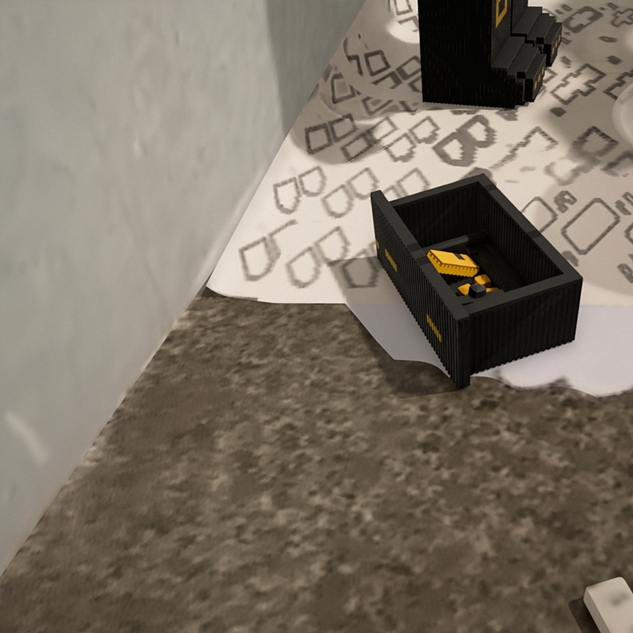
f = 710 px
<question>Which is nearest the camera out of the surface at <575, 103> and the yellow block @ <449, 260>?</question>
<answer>That's the yellow block @ <449, 260>.</answer>
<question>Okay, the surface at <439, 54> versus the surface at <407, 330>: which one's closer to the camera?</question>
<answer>The surface at <407, 330> is in front.</answer>
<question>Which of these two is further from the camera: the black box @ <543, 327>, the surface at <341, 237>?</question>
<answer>The surface at <341, 237> is further away.</answer>
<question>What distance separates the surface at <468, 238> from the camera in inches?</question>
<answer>About 16.8 inches from the camera.</answer>
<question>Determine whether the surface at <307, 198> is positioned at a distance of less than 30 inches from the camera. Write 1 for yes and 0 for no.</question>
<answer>1</answer>
